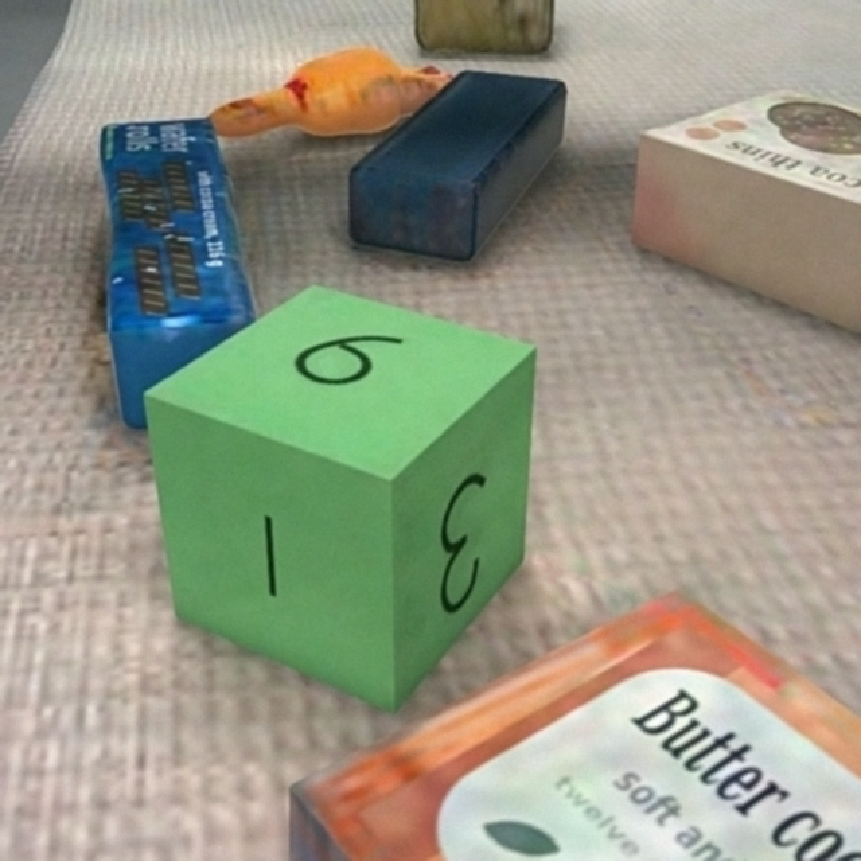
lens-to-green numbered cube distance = 256 millimetres.
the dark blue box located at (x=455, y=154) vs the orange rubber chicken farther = The orange rubber chicken.
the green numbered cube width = 105 millimetres.
